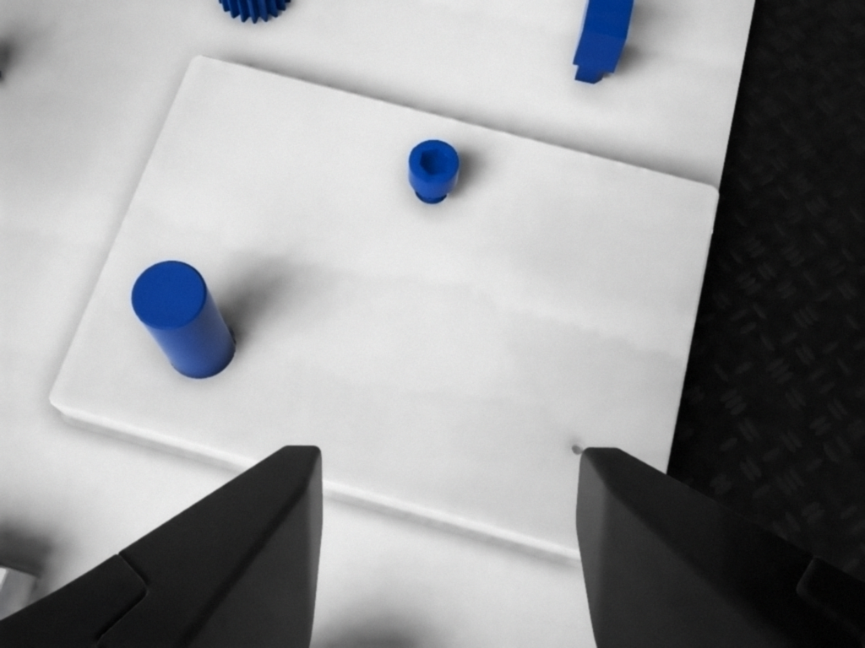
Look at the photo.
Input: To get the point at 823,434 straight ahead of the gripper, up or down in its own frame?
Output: down
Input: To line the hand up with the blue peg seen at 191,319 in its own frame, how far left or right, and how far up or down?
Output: 0.051m left; 0.011m down
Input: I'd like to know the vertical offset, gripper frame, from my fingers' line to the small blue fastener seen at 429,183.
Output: 0.009m up
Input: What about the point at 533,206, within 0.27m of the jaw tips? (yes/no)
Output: yes
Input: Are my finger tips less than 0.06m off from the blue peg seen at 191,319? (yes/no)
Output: no
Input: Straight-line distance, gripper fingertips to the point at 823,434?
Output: 0.182m
